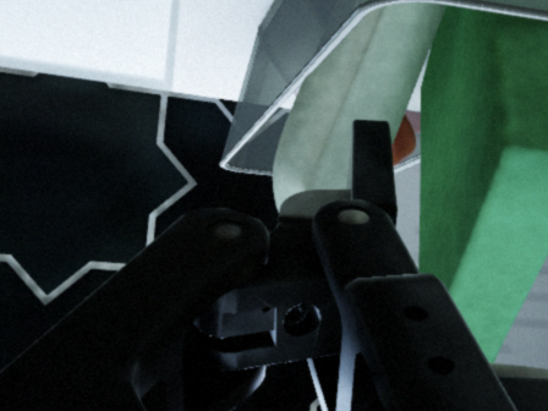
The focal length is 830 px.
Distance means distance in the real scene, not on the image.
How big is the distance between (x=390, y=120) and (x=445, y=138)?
0.015 metres

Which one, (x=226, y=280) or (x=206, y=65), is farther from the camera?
(x=206, y=65)

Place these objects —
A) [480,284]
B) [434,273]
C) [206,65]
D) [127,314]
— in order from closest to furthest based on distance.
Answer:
[127,314] < [480,284] < [434,273] < [206,65]

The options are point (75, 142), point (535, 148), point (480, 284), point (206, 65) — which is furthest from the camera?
point (75, 142)

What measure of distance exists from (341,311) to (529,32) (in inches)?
3.41

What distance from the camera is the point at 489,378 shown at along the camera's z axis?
0.280 ft

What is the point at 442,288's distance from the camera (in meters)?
0.099

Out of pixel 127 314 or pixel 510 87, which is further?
pixel 510 87

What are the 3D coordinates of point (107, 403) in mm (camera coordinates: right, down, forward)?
(-17, 20, 88)

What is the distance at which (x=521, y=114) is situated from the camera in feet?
0.484

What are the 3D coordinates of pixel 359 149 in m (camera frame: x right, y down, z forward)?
(0.015, -0.010, 0.150)

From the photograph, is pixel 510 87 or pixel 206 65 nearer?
pixel 510 87

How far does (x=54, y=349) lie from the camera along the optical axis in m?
0.095

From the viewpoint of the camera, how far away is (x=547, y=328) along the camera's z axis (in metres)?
0.531

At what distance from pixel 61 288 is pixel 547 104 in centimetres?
36.8

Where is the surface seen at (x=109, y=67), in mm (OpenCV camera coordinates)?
(-91, -76, 459)

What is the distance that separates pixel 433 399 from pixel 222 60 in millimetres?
363

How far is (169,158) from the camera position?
0.496 m

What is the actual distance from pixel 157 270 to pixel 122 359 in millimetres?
18

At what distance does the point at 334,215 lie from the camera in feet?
0.402

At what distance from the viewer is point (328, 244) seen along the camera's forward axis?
0.381ft

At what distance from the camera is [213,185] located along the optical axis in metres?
0.503

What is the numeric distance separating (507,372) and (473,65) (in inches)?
3.89
